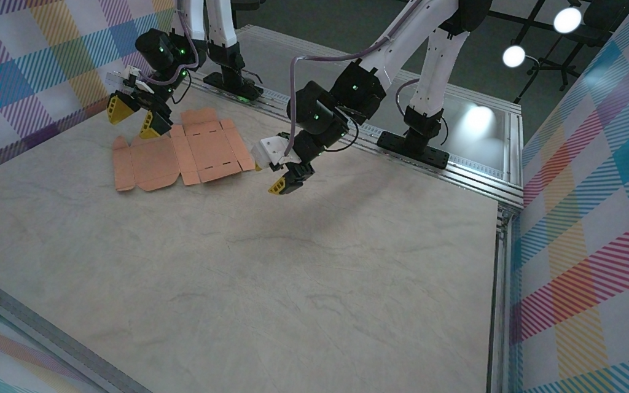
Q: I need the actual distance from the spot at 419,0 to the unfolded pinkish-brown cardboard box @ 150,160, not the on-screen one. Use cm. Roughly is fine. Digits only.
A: 67
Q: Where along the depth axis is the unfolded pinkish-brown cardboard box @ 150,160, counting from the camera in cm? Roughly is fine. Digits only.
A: 74
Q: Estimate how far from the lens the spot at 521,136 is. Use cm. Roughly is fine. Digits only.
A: 100
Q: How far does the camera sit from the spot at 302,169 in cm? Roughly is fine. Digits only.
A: 55
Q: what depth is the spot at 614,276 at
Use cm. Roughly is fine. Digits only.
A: 41
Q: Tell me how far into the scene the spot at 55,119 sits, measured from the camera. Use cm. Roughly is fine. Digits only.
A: 83
